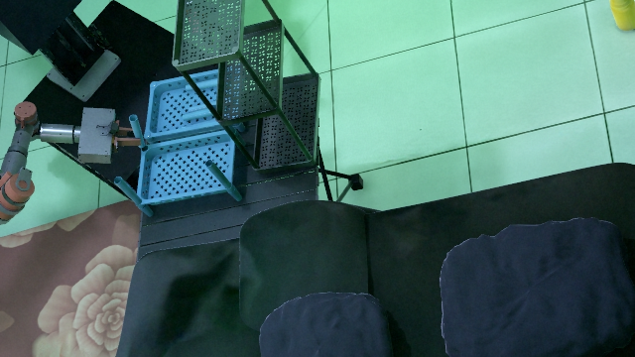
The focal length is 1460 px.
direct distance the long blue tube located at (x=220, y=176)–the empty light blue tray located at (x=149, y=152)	0.3 m.
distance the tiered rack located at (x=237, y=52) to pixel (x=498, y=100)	1.2 m.
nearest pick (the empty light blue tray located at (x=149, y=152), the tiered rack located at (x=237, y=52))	The tiered rack.
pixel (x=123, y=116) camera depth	4.2 m.
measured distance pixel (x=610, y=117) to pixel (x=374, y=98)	0.7 m.
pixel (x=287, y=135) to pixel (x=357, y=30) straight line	0.9 m.
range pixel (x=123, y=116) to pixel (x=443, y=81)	0.9 m.
